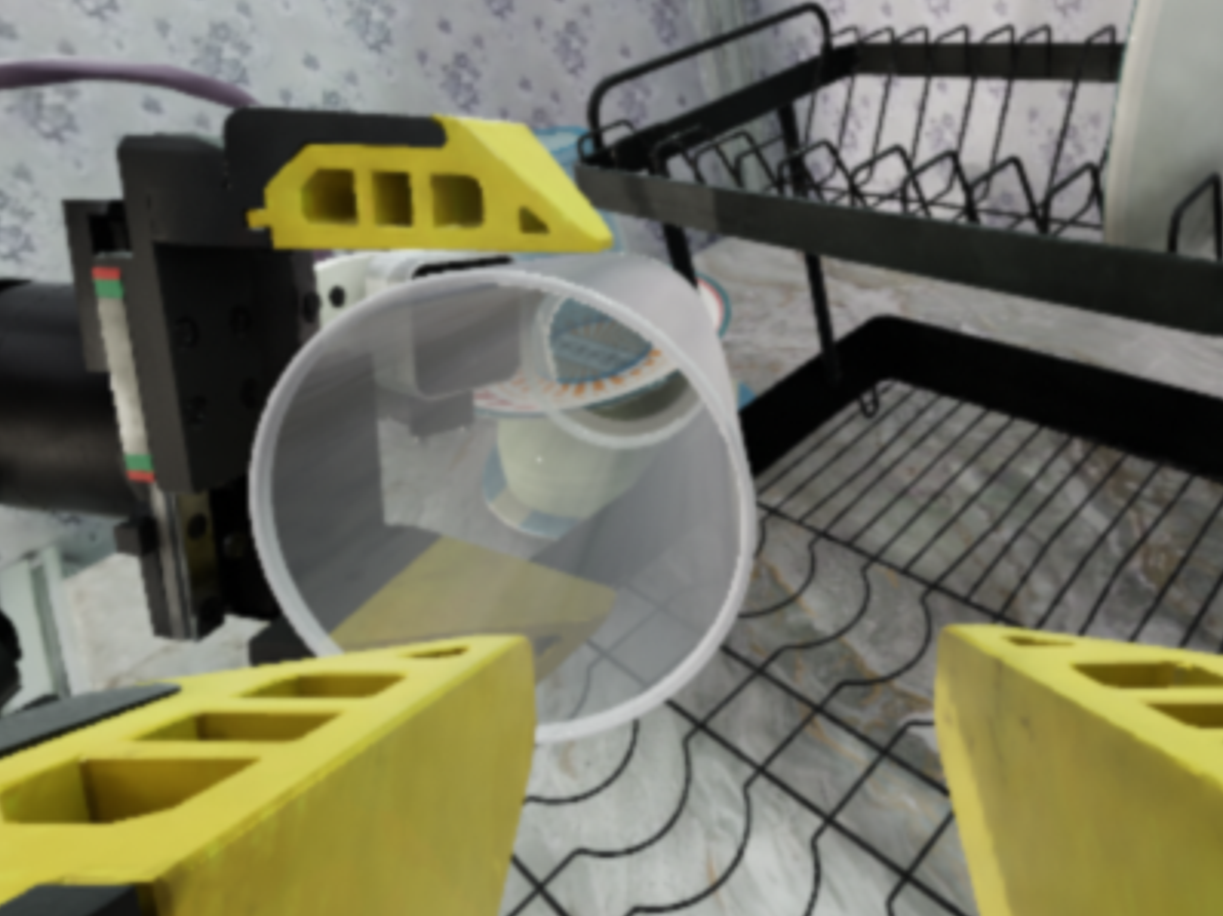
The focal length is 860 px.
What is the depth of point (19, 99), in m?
0.57
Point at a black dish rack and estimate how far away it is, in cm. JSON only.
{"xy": [1147, 425], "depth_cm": 47.3}
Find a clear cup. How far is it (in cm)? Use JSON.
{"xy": [619, 459], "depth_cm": 26.5}
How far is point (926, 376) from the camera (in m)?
0.57
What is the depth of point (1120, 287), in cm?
21.5
